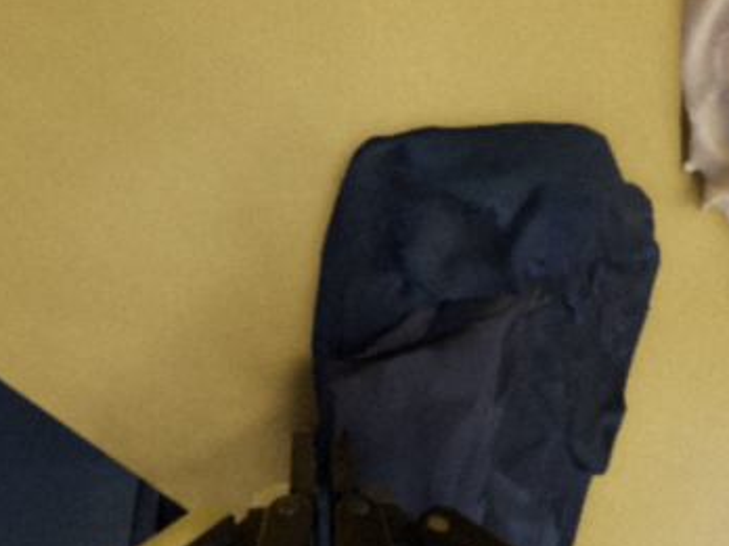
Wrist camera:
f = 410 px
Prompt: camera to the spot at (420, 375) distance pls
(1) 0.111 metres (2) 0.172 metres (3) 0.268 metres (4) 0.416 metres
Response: (2)

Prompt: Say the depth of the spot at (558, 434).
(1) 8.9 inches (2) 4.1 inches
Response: (1)

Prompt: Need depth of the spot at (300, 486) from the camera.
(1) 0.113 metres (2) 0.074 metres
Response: (1)

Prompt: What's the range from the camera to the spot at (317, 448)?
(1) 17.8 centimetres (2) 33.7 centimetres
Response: (1)

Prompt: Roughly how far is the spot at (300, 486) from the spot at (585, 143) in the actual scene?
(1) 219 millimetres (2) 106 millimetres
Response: (1)

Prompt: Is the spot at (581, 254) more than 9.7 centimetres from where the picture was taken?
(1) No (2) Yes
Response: (2)

